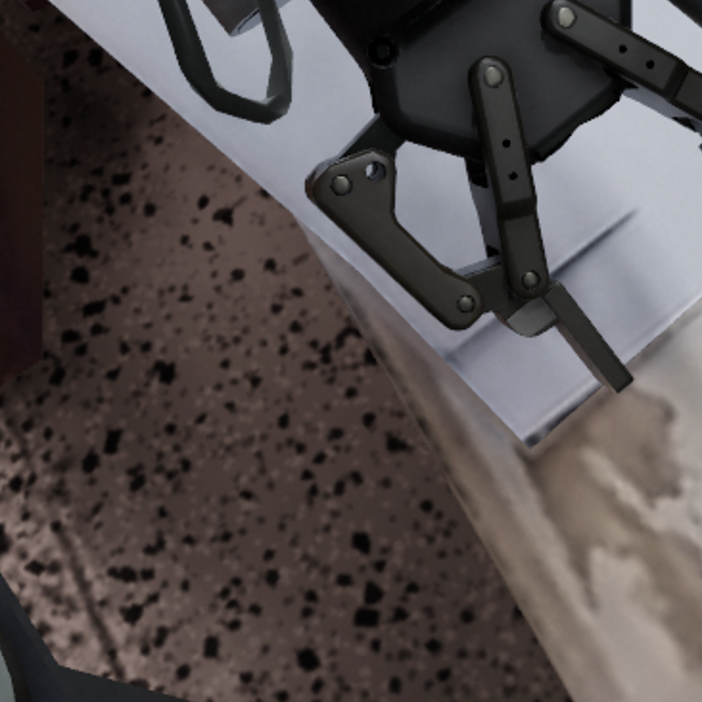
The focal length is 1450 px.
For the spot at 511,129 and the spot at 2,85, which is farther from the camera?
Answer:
The spot at 2,85
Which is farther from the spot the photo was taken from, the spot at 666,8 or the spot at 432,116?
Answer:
The spot at 666,8
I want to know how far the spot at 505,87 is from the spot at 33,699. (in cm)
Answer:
28.9 cm
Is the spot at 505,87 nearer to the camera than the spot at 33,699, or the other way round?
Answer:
The spot at 505,87
